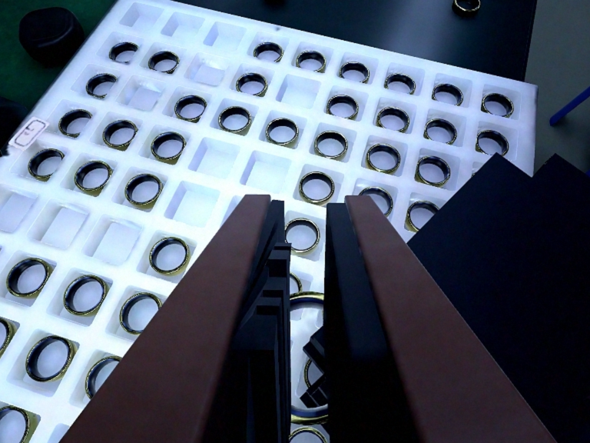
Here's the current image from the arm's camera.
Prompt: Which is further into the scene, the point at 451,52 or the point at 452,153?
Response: the point at 451,52

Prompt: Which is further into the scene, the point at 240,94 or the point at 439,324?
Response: the point at 240,94

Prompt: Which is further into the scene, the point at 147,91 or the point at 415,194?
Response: the point at 147,91

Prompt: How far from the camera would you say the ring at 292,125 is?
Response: approx. 270 mm

